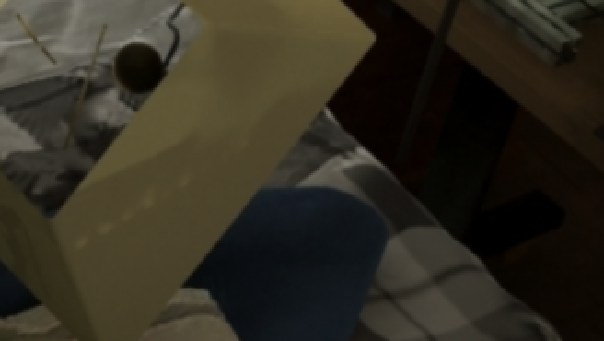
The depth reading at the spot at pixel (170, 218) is 1.29 metres.
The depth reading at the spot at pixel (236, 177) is 1.33 metres.
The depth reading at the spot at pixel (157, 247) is 1.30 metres.
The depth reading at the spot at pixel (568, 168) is 2.98 metres.
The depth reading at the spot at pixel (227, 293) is 1.48 metres.
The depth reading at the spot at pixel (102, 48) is 1.81 metres.
